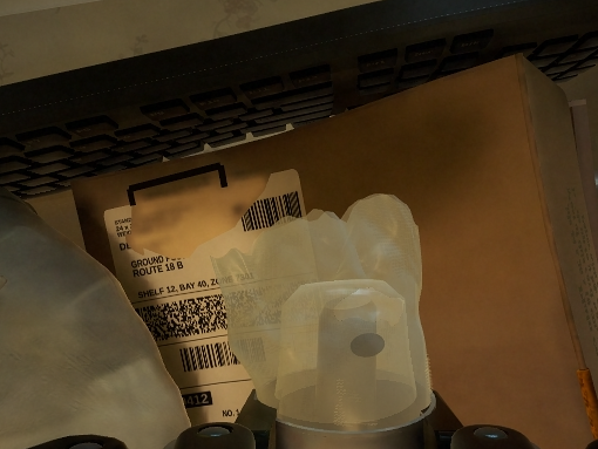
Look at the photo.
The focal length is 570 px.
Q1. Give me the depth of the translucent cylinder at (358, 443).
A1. 0.100 metres

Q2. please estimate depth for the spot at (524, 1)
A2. 0.212 metres

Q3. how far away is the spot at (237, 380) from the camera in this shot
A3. 0.269 metres

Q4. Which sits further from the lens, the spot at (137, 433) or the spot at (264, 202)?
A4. the spot at (264, 202)

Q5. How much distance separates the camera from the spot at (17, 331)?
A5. 0.202 metres

